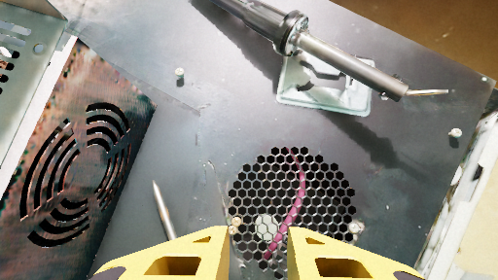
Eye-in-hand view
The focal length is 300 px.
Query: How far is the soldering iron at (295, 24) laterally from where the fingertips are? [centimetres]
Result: 1.9 cm right
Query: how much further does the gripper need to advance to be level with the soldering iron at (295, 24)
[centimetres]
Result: 10.8 cm
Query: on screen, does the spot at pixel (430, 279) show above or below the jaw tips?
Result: below
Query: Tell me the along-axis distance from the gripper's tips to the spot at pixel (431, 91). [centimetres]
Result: 7.8 cm
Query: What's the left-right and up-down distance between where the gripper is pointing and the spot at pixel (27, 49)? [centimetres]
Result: 8.9 cm left and 5.0 cm up
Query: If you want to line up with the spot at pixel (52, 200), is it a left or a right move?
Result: left
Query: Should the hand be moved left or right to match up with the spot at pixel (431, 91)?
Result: right
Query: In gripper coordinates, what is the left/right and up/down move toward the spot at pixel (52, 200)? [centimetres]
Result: 8.9 cm left and 1.2 cm down
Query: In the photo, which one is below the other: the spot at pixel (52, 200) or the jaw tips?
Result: the jaw tips
